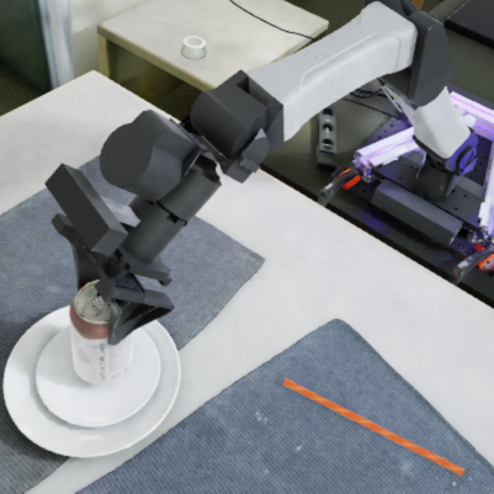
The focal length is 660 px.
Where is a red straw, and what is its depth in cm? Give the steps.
Location: (457, 471)
Edge pixels: (284, 381), (463, 472)
Span in the image = sqrt((463 - 284)**2 + (472 - 381)**2) = 201 px
Actual span ~ 22.5 cm
Distance = focal length * actual span / span in the image = 660 * 22.5 / 201 = 73.9 cm
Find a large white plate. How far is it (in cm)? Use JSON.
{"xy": [120, 439], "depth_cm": 70.5}
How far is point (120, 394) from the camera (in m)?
0.75
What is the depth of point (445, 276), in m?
1.01
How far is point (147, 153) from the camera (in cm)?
55.1
